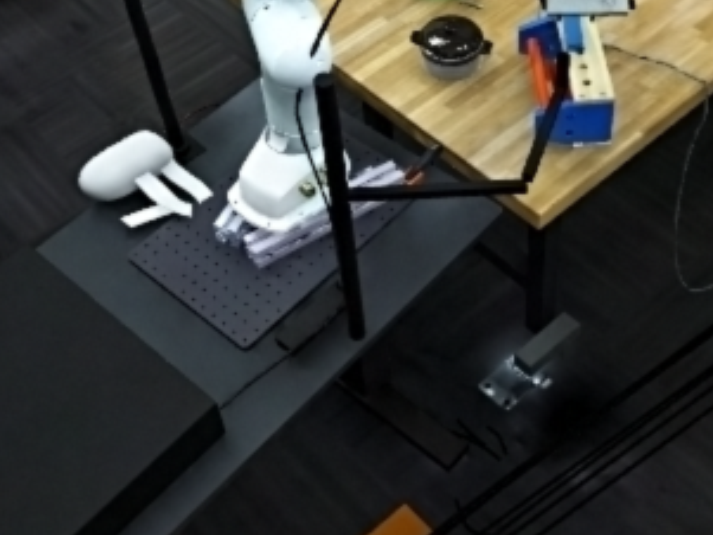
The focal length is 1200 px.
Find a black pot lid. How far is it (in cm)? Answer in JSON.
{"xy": [458, 39], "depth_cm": 230.0}
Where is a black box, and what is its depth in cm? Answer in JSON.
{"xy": [41, 417], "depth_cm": 178.2}
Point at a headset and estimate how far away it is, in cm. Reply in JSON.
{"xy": [124, 166], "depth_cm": 214.6}
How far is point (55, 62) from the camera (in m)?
3.654
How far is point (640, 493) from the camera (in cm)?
251.0
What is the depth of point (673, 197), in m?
3.063
